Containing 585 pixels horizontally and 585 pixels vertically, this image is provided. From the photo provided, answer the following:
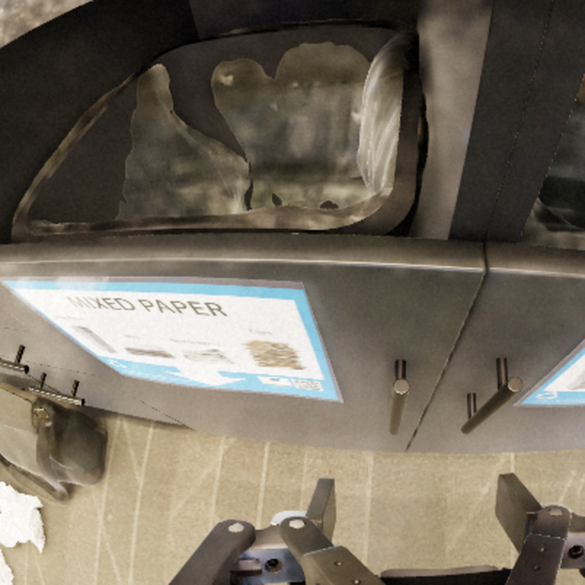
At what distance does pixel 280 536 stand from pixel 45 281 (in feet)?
0.872

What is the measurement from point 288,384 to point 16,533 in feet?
3.328

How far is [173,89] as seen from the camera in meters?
0.522

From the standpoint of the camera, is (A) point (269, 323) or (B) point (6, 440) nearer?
(A) point (269, 323)

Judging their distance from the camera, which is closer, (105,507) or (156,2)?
(156,2)

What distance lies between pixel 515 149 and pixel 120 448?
1022 millimetres

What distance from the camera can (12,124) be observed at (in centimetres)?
32.3

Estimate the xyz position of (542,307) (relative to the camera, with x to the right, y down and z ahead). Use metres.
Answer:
(0.146, 0.008, 0.196)

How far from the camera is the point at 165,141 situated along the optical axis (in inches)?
20.36

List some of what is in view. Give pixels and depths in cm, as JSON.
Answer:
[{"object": "dark bag", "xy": [29, 428], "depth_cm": 68.6}, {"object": "mixed paper cabinet door", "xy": [284, 315], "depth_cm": 25.1}]

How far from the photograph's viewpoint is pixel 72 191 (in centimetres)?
38.3

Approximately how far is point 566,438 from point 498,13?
679mm

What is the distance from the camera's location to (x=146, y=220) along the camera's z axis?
28.4 centimetres

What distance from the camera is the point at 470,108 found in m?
0.135

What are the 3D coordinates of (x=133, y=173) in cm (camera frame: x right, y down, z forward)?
(-21.6, -15.5, 47.5)

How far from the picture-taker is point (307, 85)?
0.499 metres

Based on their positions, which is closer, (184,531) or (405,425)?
(405,425)

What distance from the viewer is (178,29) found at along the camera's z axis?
58.5 cm
